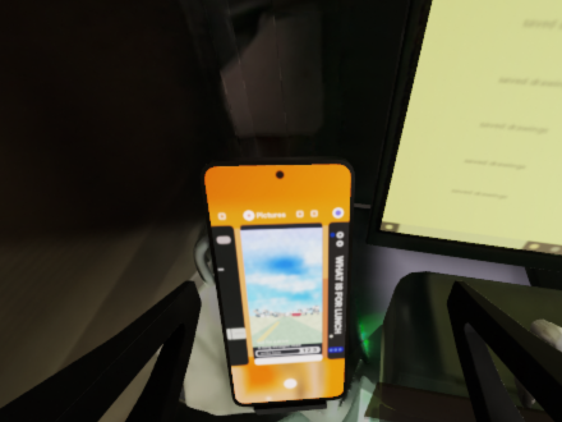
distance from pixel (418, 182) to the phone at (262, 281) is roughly eleven centimetres
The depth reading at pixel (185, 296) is eleven centimetres.
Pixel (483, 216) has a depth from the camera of seventeen centimetres.
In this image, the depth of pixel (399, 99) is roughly fourteen centimetres.
